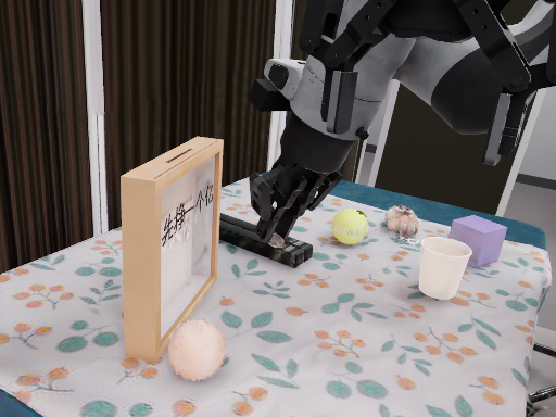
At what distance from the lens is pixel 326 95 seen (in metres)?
0.310

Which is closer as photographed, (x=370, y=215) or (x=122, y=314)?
(x=122, y=314)

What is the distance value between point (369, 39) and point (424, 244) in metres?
0.568

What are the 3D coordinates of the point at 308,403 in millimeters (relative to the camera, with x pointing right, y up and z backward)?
(34, -212, -550)

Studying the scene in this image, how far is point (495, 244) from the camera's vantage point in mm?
919

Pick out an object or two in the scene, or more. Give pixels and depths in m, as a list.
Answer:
- white cup (439, 263): 0.765 m
- brown plush keychain (396, 219): 1.017 m
- pale peach ball (199, 340): 0.552 m
- yellow green tennis ball (344, 226): 0.933 m

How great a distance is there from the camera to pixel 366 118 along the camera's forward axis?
0.502m

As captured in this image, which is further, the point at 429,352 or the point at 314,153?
the point at 429,352

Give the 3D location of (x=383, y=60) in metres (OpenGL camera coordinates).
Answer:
(0.096, 0.134, -0.459)

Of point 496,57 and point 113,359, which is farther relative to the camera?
point 113,359

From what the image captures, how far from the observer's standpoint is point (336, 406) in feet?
1.800

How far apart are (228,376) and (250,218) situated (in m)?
0.496

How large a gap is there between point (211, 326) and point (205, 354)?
0.120 ft

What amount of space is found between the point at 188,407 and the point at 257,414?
73mm

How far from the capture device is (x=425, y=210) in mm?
1192

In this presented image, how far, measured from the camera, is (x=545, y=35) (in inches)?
17.62

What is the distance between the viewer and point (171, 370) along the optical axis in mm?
581

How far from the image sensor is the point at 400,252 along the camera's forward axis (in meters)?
0.949
